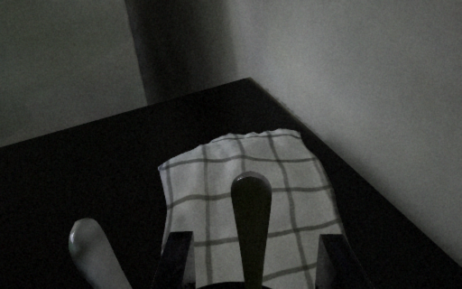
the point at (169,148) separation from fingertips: 0.314 m
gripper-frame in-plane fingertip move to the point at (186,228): Left: 0.044 m; down: 0.091 m
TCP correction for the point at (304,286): Right: 0.043 m; down: 0.101 m
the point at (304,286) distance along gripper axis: 0.109 m
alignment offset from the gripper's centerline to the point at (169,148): Left: 0.078 m; down: 0.066 m
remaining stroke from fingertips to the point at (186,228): 0.168 m
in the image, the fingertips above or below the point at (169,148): Below
